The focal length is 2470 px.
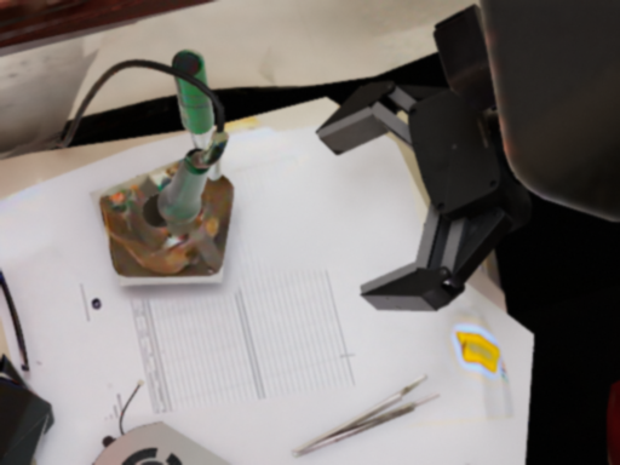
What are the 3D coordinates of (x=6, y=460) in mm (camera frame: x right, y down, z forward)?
(-192, 145, 1564)

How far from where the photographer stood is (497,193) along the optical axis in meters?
1.45

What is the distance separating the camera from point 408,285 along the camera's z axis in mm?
1461

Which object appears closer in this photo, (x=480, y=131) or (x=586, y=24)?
(x=586, y=24)

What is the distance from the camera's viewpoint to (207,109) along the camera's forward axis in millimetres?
1496

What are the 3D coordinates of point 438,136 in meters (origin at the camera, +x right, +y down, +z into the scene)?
(0.077, -0.058, 1.475)

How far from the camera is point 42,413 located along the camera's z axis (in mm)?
1572

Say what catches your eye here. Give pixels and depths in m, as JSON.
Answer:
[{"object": "thin black cable", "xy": [15, 317], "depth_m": 1.611}, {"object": "steel tweezers", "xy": [306, 448], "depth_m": 1.551}, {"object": "soldering iron", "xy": [181, 210], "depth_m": 1.526}]

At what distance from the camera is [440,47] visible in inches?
54.38

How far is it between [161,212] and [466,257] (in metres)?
0.21

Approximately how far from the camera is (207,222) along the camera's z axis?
62.94 inches

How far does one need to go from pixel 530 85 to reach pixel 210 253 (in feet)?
2.35

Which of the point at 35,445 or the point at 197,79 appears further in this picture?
the point at 35,445

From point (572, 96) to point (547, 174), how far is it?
32 mm

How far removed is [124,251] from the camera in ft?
5.24

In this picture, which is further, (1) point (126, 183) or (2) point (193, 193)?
(1) point (126, 183)

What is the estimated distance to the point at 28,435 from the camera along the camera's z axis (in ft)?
5.14

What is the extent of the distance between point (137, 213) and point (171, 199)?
3.83 inches
